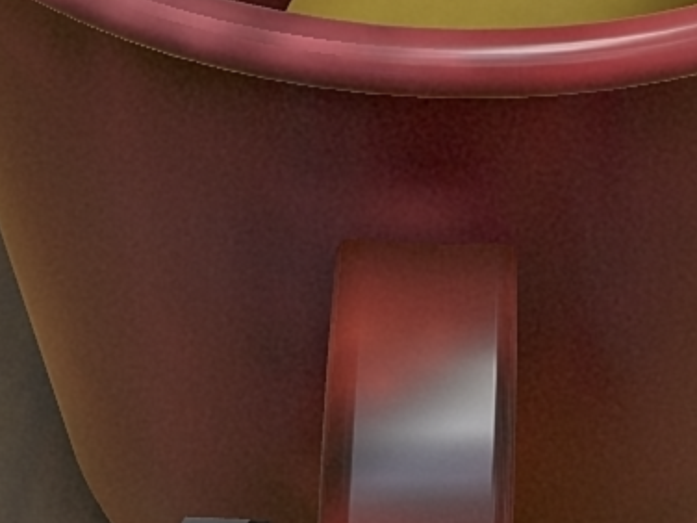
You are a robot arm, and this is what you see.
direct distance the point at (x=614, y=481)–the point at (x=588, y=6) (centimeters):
4
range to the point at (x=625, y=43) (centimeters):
11
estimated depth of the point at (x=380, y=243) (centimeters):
13
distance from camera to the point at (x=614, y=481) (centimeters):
16
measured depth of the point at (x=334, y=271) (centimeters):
13
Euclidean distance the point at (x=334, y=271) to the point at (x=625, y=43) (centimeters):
3
